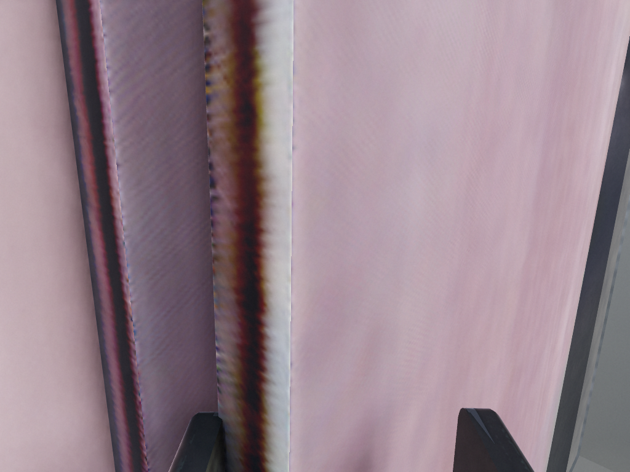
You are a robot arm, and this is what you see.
<question>Compare the depth of the point at column 451, row 83 and the point at column 485, row 310; which is closer to the camera?</question>
<answer>The point at column 451, row 83 is in front.</answer>
<question>Estimate the distance between the camera and the point at column 422, row 238.</question>
<answer>I'd estimate 94 millimetres.</answer>
<question>Would the point at column 440, row 219 be farther from the viewpoint than the point at column 109, row 86?</question>
<answer>yes</answer>
<question>how far the point at column 241, row 114 from the point at column 422, row 238</question>
<answer>Estimated: 50 millimetres.</answer>
